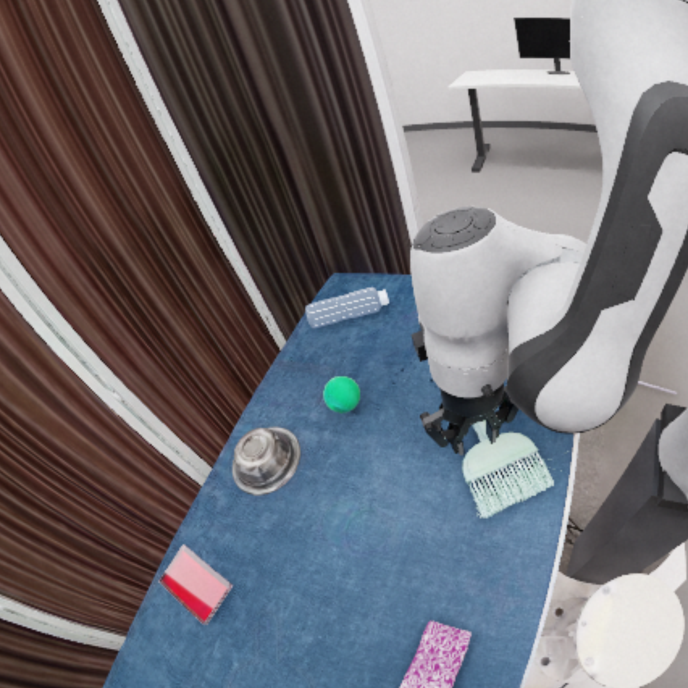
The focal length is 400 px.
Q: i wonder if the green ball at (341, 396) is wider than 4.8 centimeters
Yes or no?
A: Yes
